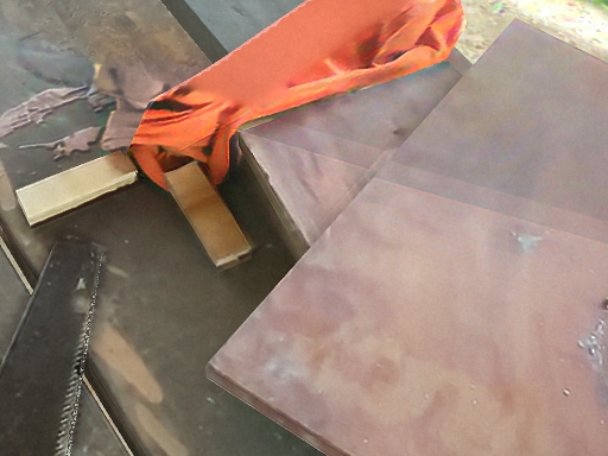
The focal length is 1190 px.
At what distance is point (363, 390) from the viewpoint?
2.164 ft

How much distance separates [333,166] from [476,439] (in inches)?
8.62

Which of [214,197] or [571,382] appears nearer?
[571,382]

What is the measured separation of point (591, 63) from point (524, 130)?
0.084 meters

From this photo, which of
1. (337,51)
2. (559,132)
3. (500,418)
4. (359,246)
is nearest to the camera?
(500,418)

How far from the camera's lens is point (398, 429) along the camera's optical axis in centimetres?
64.5

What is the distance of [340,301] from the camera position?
696mm

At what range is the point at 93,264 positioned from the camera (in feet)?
2.569

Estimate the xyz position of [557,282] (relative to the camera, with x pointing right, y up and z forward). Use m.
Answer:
(0.151, -0.032, 0.708)

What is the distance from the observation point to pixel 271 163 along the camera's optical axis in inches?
30.66

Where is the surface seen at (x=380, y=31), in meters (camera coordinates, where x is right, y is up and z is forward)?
(0.055, 0.140, 0.847)

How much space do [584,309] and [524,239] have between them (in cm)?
5.9

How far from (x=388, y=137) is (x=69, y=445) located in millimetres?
288

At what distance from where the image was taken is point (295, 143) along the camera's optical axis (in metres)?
0.790

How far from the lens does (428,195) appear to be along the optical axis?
2.452ft

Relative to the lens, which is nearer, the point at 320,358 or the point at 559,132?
the point at 320,358

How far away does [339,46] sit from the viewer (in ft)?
2.745
